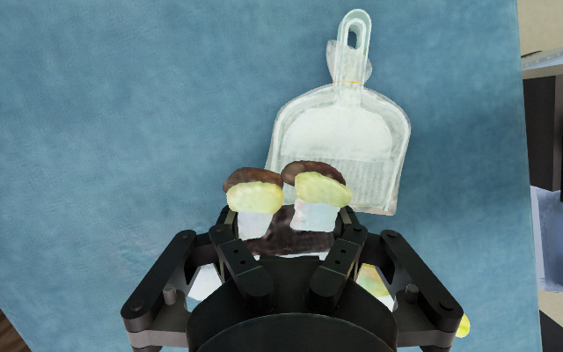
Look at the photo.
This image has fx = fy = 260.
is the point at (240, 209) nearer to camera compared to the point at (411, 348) yes
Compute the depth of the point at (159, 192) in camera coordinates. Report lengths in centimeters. 31.5 centimeters
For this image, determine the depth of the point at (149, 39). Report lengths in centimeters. 27.3 centimeters
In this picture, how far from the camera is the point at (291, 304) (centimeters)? 10.6 centimeters
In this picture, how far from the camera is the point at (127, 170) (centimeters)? 30.8 centimeters
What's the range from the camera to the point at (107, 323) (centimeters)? 36.3 centimeters
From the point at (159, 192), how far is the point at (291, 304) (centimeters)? 26.2 centimeters
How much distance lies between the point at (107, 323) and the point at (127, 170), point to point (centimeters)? 23.0 centimeters
